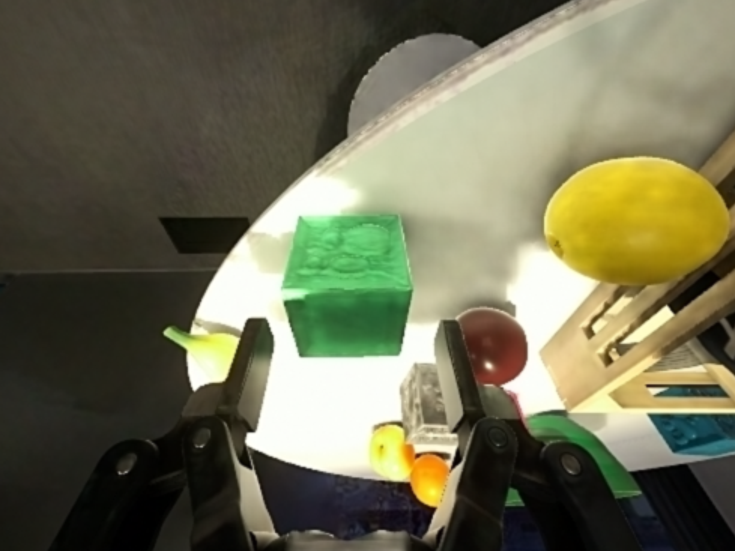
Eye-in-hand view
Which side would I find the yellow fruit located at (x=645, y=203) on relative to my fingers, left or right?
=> Right.
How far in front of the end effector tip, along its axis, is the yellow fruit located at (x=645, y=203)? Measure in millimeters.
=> ~11 mm.
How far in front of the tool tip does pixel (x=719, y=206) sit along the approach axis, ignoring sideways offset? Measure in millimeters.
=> ~9 mm.
